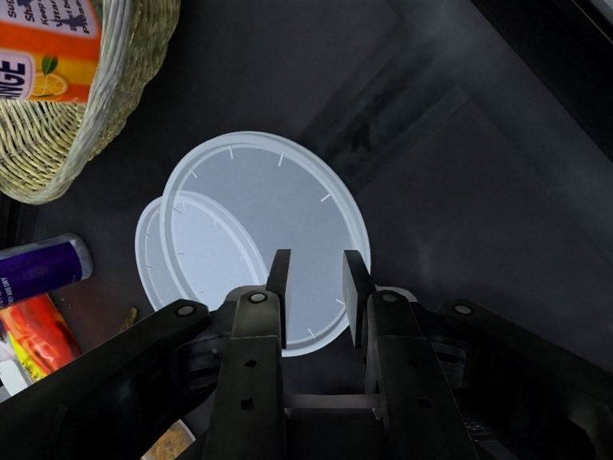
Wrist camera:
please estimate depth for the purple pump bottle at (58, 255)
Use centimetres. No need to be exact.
Somewhere near 26 centimetres.
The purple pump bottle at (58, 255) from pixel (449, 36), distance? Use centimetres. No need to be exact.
I get 31 centimetres.
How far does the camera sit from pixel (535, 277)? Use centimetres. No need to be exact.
I'd say 11 centimetres.
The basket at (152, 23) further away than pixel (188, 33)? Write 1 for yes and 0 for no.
0
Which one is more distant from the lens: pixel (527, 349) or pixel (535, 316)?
Pixel (535, 316) is deeper.
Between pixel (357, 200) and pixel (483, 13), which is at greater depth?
I think pixel (357, 200).
